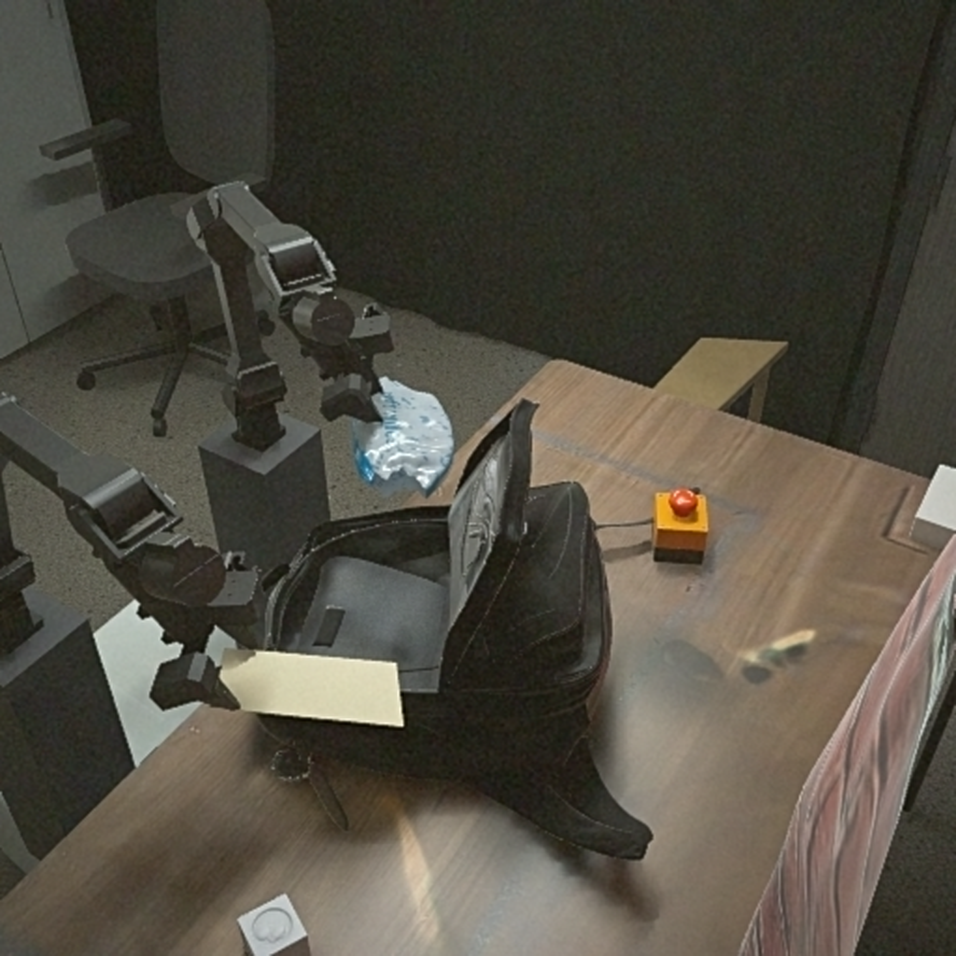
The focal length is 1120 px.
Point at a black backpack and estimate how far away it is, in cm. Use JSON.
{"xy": [445, 581], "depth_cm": 150.7}
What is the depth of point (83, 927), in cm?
115.9
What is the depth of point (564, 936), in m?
1.150
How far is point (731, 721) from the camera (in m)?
1.362
